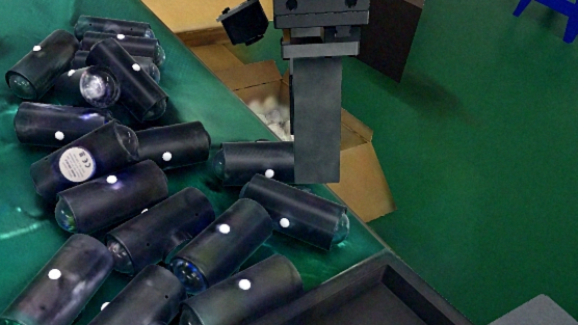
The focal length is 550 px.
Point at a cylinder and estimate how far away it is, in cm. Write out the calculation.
Location: (40, 79)
Endpoints: (14, 94), (76, 38)
Size in the image = √((76 - 14)² + (94 - 38)²) = 84 px
Physical size ≈ 11.5 cm
Depth = focal length × physical size / size in the image = 550 × 11.5 / 84 = 75.3 cm
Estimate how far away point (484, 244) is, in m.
1.620
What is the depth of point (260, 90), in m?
1.620
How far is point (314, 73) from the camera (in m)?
0.287
